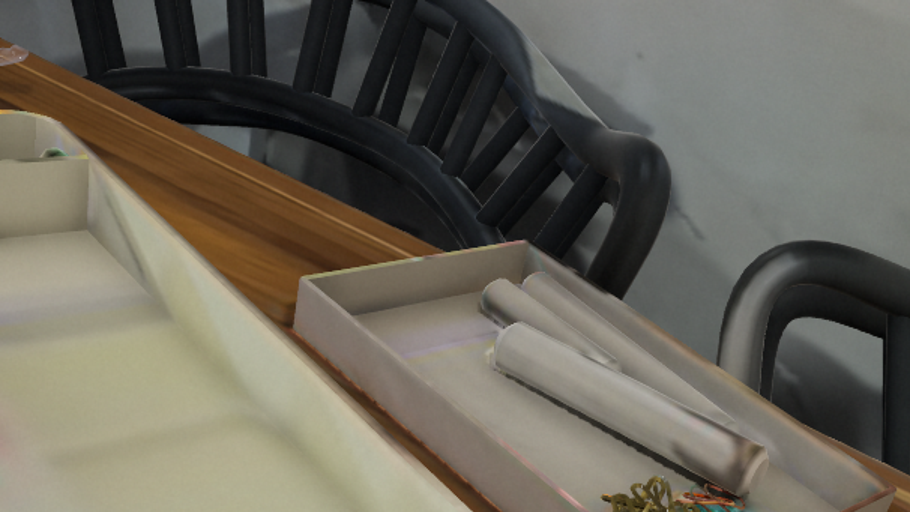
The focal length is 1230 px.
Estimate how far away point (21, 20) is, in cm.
94.4
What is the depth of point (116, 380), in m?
0.284
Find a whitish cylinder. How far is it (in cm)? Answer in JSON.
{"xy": [562, 379], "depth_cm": 45.8}
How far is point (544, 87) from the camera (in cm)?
63.3
